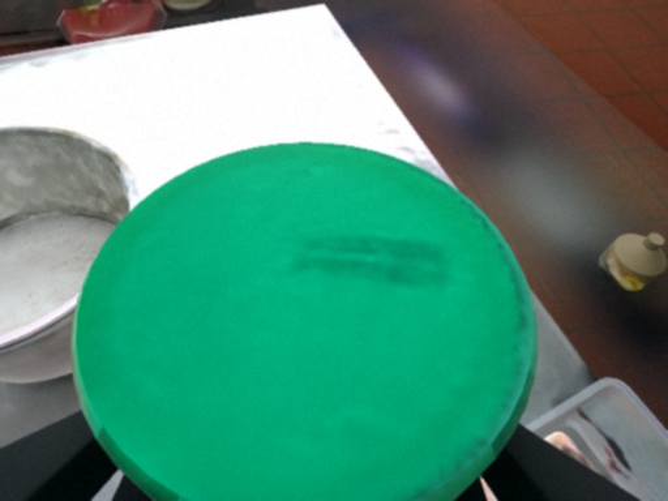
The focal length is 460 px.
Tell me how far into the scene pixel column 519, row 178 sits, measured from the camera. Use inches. 60.7 in
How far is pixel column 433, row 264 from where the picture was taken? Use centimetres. 6.6 cm
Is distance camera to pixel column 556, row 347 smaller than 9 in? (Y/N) N
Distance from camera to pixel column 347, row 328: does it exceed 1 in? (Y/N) Y
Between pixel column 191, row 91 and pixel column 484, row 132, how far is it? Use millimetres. 1351 mm
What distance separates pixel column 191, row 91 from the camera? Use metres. 0.533 m
